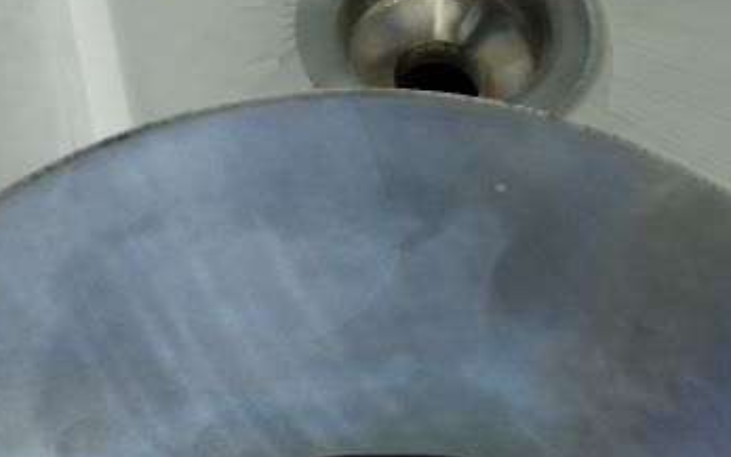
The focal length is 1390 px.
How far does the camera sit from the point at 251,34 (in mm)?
529

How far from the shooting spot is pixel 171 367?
157 millimetres

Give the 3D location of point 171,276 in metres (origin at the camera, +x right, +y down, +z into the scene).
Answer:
(-0.023, 0.006, 0.164)

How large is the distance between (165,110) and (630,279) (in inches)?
13.95

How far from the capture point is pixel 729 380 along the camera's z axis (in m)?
0.16

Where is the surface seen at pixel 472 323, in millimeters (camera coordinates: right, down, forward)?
(12, 11, 161)

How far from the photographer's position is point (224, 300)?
162 millimetres

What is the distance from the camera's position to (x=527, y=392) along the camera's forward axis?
0.16 meters

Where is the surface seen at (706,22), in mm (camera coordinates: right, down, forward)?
(129, -78, 538)

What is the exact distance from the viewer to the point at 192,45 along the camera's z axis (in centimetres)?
52.4

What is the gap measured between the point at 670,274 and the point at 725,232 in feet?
0.03

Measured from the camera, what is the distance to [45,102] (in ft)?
0.99

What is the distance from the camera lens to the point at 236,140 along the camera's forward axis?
0.18 meters

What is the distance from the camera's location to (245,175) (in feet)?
0.57
